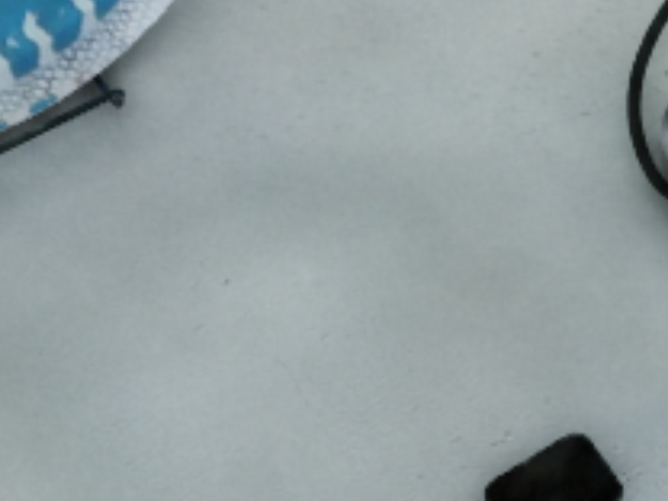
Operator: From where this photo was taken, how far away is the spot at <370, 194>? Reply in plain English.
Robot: Depth: 1.38 meters.
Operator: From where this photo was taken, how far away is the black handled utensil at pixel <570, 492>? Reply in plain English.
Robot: Depth: 1.27 meters.
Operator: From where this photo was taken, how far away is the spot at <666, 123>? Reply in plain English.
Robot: Depth: 1.34 meters.
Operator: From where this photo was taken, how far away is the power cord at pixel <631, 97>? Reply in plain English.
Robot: Depth: 1.36 meters.
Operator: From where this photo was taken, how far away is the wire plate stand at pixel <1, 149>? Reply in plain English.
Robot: Depth: 1.37 meters.
